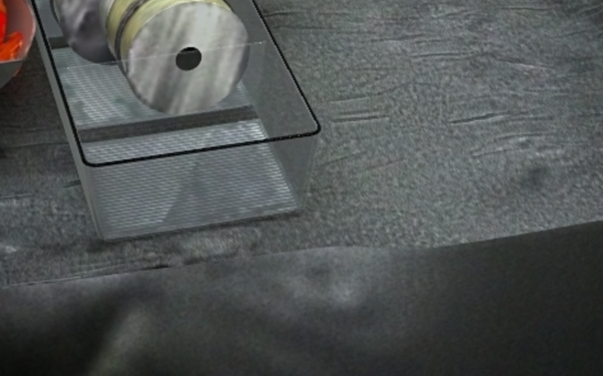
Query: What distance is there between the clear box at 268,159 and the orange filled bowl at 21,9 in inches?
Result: 8.6 in.
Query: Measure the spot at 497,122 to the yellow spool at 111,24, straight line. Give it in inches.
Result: 9.4 in.
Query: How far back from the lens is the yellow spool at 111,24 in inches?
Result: 41.4 in.
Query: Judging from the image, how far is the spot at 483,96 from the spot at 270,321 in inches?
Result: 8.6 in.
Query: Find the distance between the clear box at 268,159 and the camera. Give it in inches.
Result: 37.4 in.
